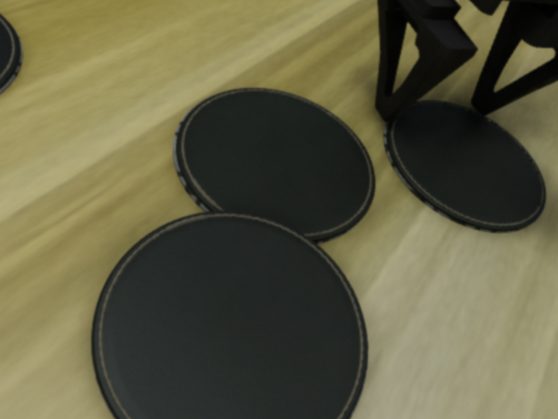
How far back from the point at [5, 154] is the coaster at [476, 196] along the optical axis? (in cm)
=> 5.7 centimetres
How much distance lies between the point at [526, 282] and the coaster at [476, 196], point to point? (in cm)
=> 5.3 centimetres
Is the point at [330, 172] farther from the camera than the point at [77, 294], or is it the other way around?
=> The point at [330, 172]
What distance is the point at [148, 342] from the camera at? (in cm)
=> 17.0 centimetres
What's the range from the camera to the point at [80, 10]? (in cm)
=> 28.3 centimetres
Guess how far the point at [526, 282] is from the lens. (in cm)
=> 24.3 centimetres
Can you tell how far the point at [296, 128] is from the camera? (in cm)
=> 26.2 centimetres
